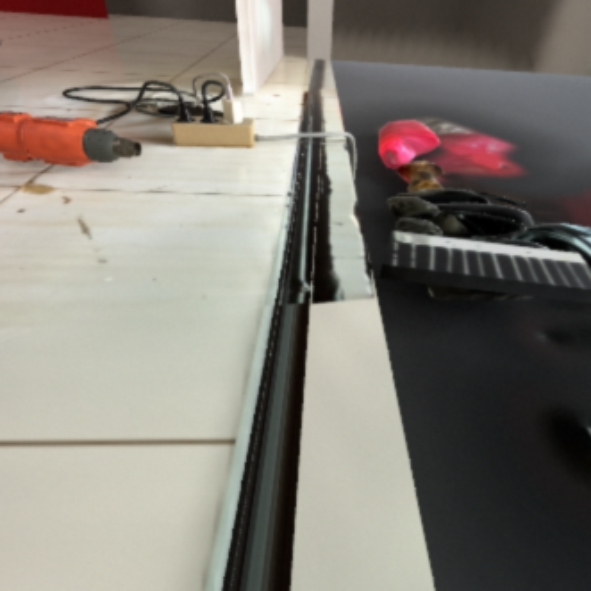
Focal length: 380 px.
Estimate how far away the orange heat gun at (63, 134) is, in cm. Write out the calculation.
Actual size ≈ 7.5 cm
Edge pixels: (61, 164), (65, 117)
Size in pixels = sqrt((65 - 61)^2 + (164 - 117)^2) = 47 px
Depth = focal length * actual size / size in pixels = 380 * 7.5 / 47 = 60.6 cm
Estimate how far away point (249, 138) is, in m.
0.77
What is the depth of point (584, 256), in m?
0.73
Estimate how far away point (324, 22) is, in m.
1.58
